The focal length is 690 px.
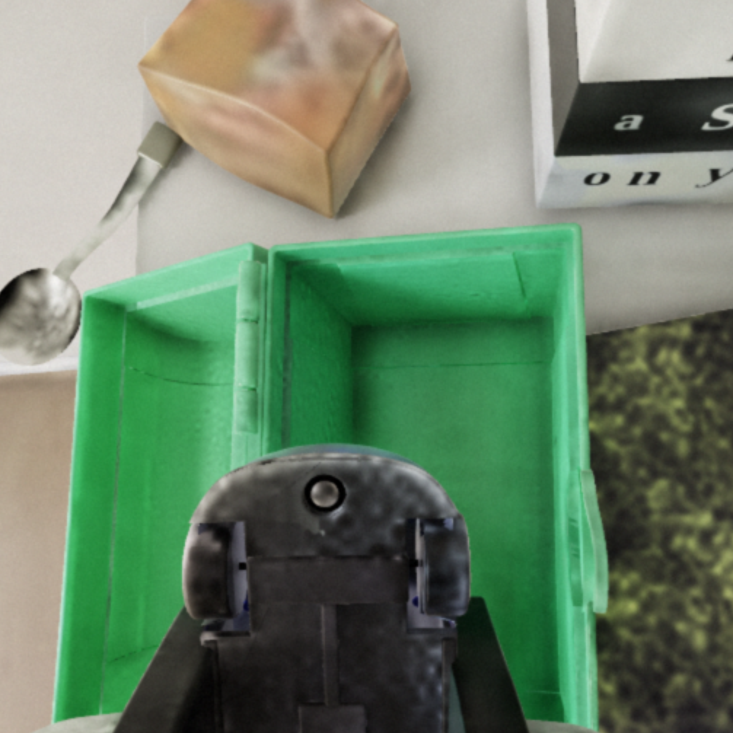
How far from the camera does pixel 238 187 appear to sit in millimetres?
254

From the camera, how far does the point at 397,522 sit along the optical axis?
3.20 inches

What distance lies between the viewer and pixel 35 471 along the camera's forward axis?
34.25 inches

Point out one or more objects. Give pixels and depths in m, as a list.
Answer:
- small toy car (350, 561): 0.081 m
- small orange-brown box (321, 88): 0.216 m
- metal spoon (26, 303): 0.244 m

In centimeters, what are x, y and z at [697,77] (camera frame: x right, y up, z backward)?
(8.0, 6.9, -16.6)

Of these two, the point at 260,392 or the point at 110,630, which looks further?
the point at 110,630

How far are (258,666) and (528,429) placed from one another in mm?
137

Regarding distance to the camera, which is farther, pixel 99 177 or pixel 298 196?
pixel 99 177

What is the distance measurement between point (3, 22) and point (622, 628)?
34.0 centimetres

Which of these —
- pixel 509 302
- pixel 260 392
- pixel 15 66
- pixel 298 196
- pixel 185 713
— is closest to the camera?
pixel 185 713

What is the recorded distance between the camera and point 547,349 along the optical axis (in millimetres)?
209

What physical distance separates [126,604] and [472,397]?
0.128 meters

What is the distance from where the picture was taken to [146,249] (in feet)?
0.828

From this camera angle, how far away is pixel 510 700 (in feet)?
0.247

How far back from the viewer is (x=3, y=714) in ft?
2.666

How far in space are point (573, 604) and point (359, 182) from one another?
162 mm

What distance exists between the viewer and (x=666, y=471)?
208 millimetres

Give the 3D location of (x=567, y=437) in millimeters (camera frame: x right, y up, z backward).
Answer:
(47, -17, -157)
